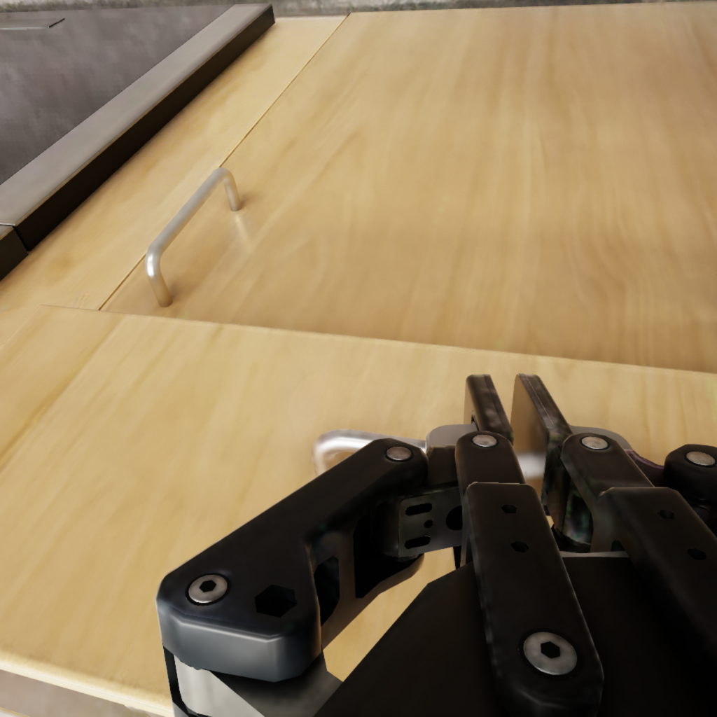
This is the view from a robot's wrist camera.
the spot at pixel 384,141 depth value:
45.2 centimeters
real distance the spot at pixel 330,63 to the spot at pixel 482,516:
59.0 centimeters
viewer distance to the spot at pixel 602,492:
10.3 centimeters
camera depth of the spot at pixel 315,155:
44.7 centimeters
